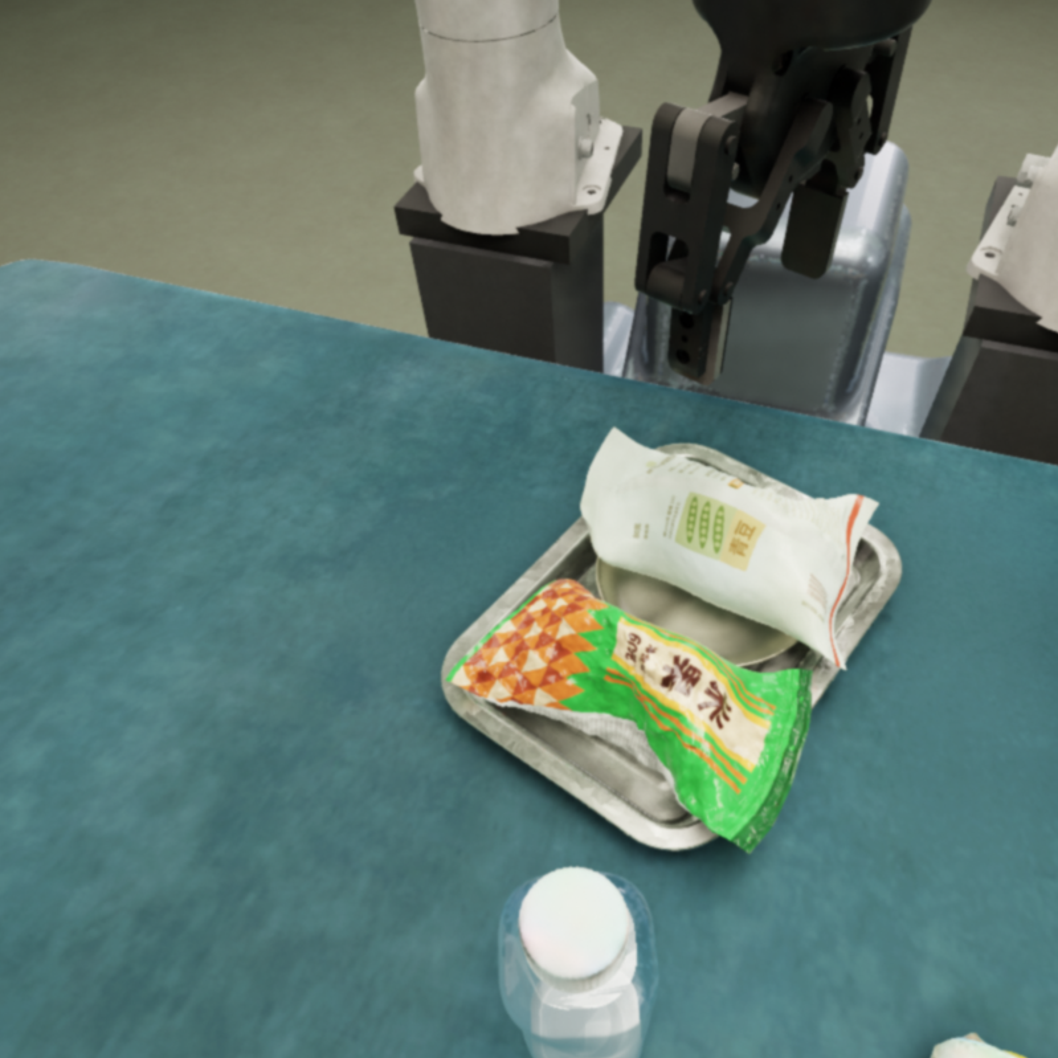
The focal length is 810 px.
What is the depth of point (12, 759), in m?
0.457
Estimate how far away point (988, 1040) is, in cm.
35.6
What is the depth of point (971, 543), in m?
0.514
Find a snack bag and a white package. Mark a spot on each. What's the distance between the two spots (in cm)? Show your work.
Snack bag: pixel (746, 722), depth ~ 38.9 cm
White package: pixel (683, 526), depth ~ 44.6 cm
Offset in the image plane ~ 10.4 cm
Depth offset = 44.6 - 38.9 = 5.7 cm
Total distance = sqrt(offset in the image plane**2 + depth offset**2) = sqrt(10.4**2 + 5.7**2) = 11.9 cm
